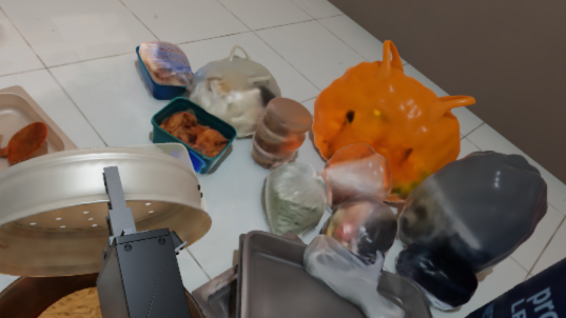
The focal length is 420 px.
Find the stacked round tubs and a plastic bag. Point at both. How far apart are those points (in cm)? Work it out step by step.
Stacked round tubs: pixel (283, 139), depth: about 104.3 cm
Plastic bag: pixel (326, 262), depth: about 82.8 cm
Offset across the image: about 26.4 cm
Depth offset = 104.3 - 82.8 = 21.5 cm
Straight-line distance = sqrt(offset across the image^2 + depth offset^2) = sqrt(26.4^2 + 21.5^2) = 34.0 cm
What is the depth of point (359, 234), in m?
0.89
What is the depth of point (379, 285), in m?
0.89
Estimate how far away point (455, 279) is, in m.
0.95
